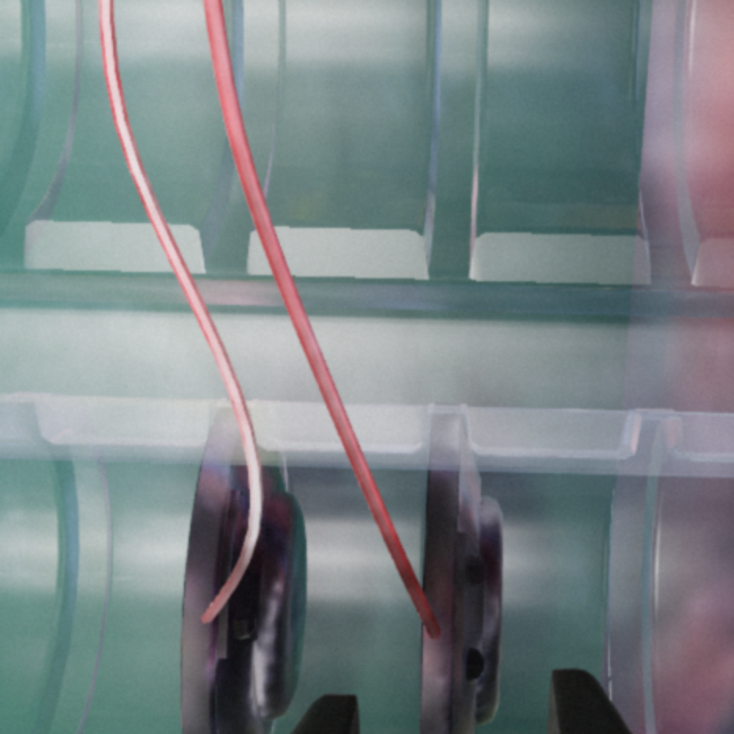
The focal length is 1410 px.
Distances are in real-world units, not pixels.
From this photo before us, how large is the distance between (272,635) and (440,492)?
2.1 cm

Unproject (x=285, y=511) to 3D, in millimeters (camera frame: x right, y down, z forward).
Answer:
(-8, 14, 134)

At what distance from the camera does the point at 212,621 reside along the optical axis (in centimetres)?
12.0

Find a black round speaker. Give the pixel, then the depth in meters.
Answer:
[459,621], 0.120 meters

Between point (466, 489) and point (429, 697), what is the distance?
0.76 inches

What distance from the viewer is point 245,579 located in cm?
12.5

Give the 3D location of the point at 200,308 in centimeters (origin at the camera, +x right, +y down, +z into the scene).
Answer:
(-1.2, -0.4, 10.0)

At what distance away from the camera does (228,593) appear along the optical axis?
0.12 meters

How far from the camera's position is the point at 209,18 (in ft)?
0.29

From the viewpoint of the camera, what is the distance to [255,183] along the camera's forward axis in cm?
9.4

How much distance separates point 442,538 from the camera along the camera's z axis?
120 mm

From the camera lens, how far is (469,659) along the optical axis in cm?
12.2

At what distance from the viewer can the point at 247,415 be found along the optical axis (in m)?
0.10
